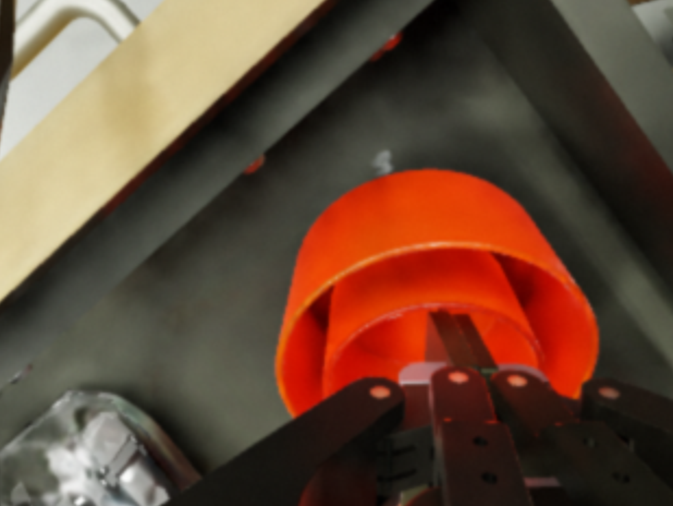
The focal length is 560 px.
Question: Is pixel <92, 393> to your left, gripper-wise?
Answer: yes

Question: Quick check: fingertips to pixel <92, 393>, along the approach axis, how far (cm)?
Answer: 3.3 cm

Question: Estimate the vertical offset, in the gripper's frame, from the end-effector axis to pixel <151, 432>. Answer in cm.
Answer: down by 4.5 cm

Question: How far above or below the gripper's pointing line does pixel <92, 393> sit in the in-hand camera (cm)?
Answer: down by 3.5 cm

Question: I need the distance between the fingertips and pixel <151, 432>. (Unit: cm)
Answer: 11.2 cm

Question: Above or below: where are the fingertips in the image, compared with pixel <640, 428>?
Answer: above

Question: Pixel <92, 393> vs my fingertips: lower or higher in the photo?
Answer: lower

